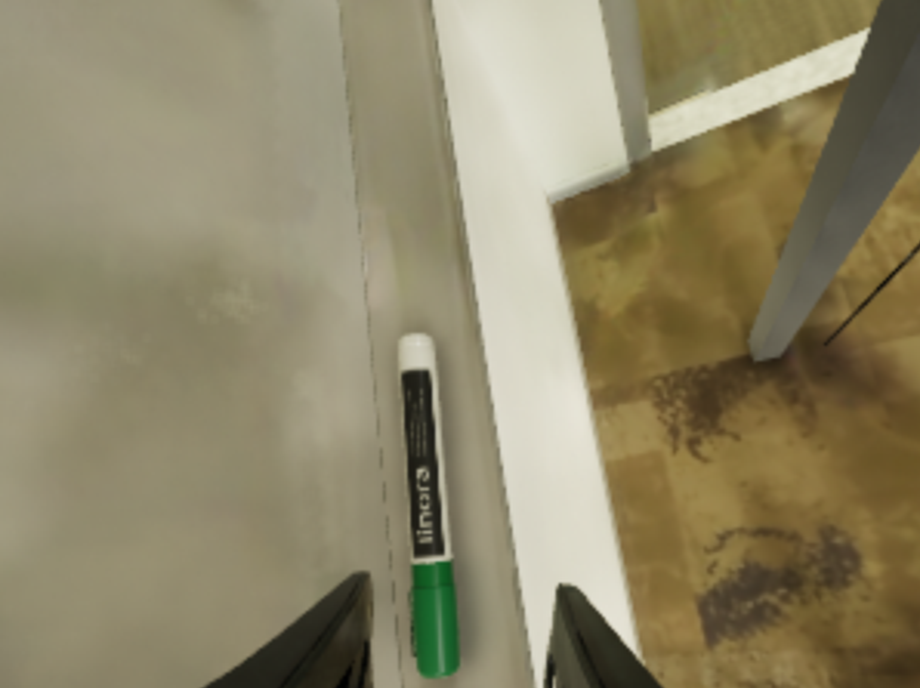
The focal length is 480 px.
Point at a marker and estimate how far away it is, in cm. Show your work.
Position in the image: (427, 414)
Opposite edges: (417, 333), (433, 585)
Apparent size = sqrt((433 - 417)^2 + (585 - 333)^2) = 253 px
Physical size ≈ 10.1 cm
Depth = focal length * physical size / apparent size = 480 * 10.1 / 253 = 19.2 cm
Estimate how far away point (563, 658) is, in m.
0.07
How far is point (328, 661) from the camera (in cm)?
6.7
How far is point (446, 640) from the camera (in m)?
0.18
